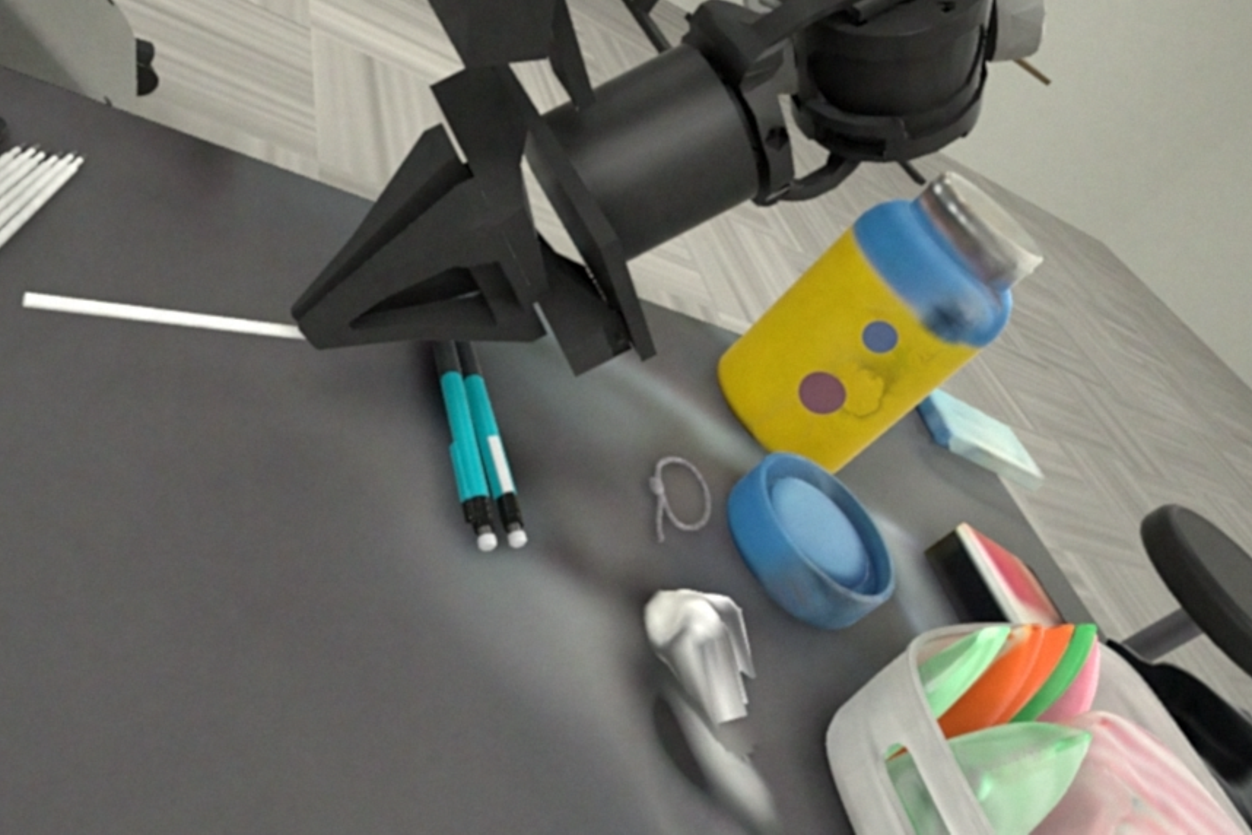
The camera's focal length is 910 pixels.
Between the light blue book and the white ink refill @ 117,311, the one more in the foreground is the white ink refill.
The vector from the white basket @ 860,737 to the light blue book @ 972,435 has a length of 41.5 centimetres.
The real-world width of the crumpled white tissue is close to 5.1 centimetres.
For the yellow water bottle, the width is 9.9 centimetres.
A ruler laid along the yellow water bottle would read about 19.9 centimetres.
